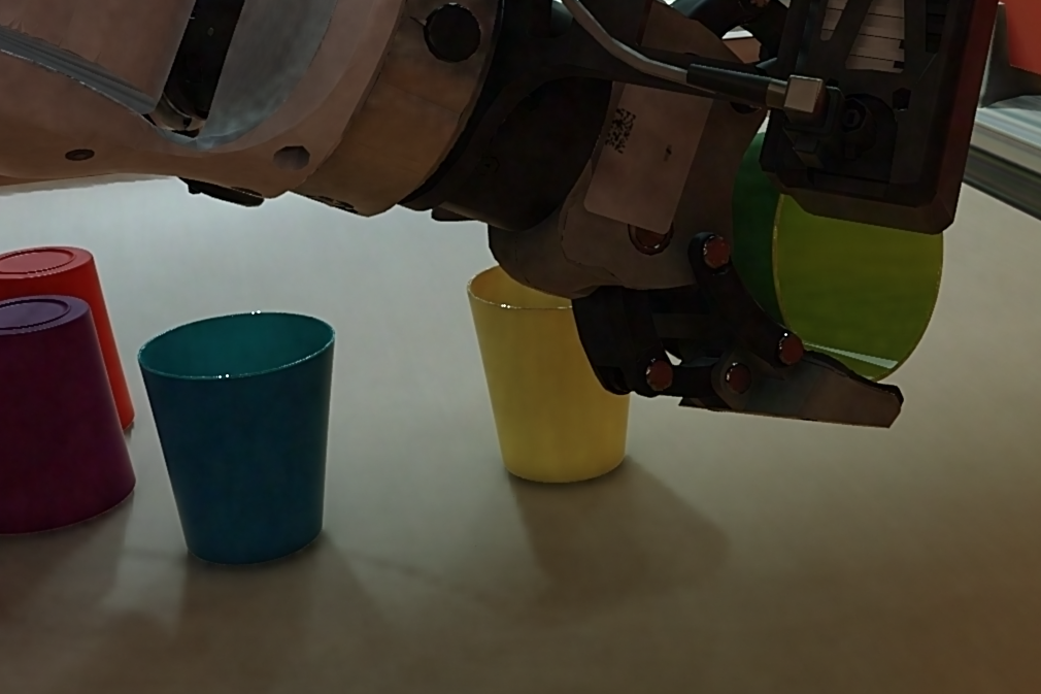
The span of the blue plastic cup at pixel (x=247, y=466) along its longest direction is 10.2 cm.
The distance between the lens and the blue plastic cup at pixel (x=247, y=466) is 63.3 cm.
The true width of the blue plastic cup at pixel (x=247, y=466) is 6.3 cm.
